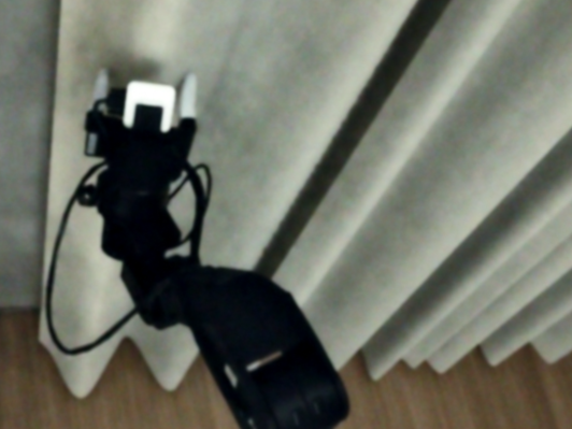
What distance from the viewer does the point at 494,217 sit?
1.602 m

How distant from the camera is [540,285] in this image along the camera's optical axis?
5.915 ft

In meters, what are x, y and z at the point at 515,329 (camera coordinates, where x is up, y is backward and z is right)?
(-0.242, -2.133, 0.481)

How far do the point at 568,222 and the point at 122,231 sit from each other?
0.920 m

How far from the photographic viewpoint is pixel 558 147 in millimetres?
1416

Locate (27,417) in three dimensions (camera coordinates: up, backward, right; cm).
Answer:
(-41.6, -196.2, -53.0)

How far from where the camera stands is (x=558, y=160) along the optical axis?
141.9 centimetres

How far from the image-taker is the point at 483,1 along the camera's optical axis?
911mm

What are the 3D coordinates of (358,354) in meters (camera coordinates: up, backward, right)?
(-0.311, -2.212, 0.158)

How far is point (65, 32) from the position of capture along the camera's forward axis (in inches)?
41.65

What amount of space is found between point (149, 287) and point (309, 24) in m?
0.328

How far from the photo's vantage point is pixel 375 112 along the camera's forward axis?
1.264 meters

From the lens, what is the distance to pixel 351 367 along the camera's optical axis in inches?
86.37

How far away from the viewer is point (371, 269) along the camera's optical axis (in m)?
1.665

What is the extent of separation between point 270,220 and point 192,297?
0.527 meters
